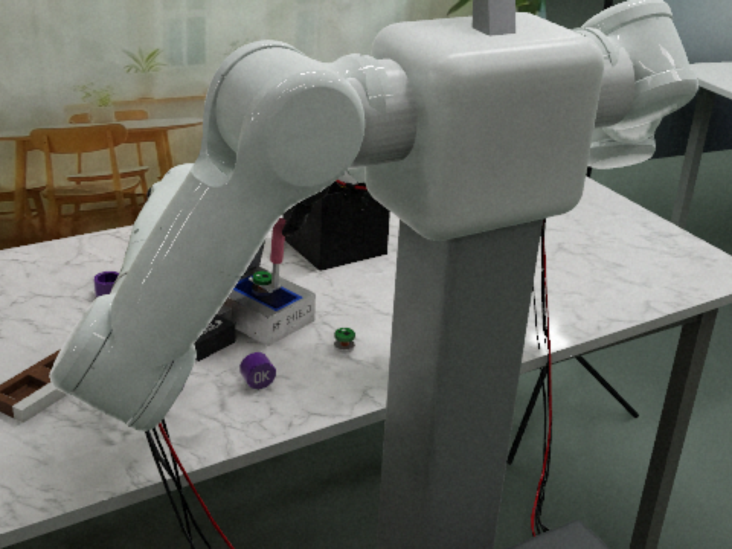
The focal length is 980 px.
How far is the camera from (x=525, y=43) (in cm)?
93.4

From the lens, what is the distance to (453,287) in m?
1.026

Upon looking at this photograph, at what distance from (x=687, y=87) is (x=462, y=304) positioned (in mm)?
342

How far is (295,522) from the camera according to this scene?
2.227 meters

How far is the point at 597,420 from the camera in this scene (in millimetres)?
2610

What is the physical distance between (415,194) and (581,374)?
1.962 m

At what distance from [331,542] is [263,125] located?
1520 millimetres

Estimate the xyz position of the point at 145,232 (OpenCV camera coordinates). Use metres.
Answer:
(-0.242, -0.046, 1.091)

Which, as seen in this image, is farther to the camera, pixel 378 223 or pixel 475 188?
pixel 378 223

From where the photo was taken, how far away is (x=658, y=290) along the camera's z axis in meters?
1.724

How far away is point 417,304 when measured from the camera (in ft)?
3.573

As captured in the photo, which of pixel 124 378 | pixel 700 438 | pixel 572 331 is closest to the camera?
pixel 124 378

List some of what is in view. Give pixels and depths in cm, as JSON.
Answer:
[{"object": "fork", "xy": [276, 249], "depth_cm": 148.6}, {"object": "cap", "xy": [260, 372], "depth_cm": 139.6}]

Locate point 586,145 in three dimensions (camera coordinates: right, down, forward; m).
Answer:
(0.226, -0.132, 1.002)

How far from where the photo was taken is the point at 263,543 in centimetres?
216.5

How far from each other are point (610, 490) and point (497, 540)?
1.141ft

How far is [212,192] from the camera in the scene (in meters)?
0.877

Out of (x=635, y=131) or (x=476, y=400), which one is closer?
(x=476, y=400)
